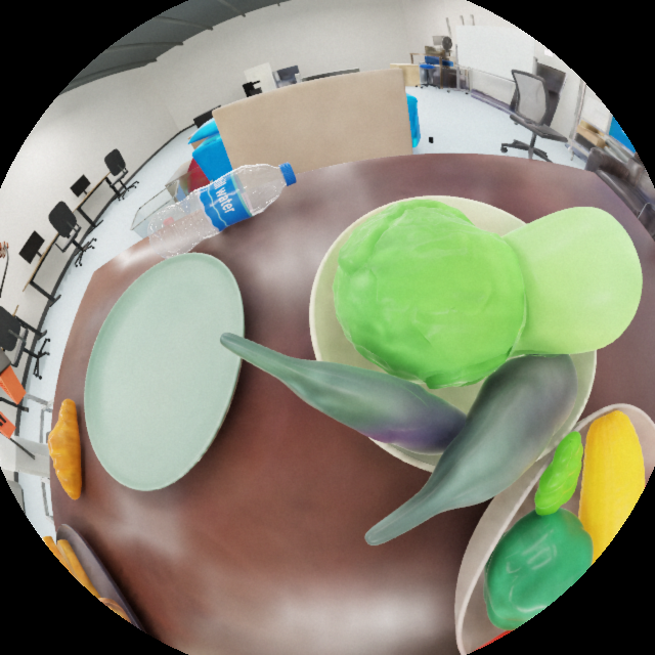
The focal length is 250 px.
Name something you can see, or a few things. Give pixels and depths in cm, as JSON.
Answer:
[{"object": "toy cabbage", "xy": [395, 267], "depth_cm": 8.1}, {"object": "light green toy vegetable", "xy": [590, 264], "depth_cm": 4.9}, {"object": "toy eggplant", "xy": [378, 399], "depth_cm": 6.6}, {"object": "empty green plate", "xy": [188, 385], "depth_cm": 18.8}, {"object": "green toy pepper", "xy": [501, 543], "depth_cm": 6.1}, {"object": "croissant", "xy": [69, 406], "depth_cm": 19.7}]

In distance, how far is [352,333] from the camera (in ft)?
0.323

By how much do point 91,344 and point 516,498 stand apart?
1.659ft

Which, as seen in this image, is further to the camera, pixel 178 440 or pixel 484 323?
pixel 178 440

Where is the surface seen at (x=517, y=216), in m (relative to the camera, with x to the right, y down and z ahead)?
(0.226, -0.132, 0.209)

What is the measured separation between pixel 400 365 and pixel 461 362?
0.023 metres

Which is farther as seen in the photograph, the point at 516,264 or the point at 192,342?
the point at 192,342

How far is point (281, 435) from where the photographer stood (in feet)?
0.529

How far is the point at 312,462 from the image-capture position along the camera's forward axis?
0.149m

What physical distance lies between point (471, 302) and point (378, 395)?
0.139 ft

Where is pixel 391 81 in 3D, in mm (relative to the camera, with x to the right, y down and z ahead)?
(161, -618, 377)

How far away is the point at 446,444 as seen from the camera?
0.253 ft

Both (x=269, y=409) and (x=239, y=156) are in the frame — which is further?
(x=239, y=156)

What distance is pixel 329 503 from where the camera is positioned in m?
0.133

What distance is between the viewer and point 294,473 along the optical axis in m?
0.147

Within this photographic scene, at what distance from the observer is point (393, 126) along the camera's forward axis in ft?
1.580

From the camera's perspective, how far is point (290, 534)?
0.412 feet
